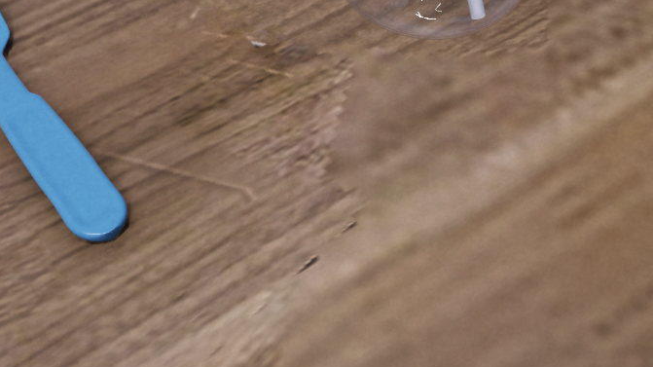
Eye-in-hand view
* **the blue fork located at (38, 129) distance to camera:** 0.215 m
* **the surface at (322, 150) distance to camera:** 0.213 m
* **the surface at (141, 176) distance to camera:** 0.210 m
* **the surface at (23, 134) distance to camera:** 0.214 m
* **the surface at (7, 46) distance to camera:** 0.242 m
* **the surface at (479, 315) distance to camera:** 0.182 m
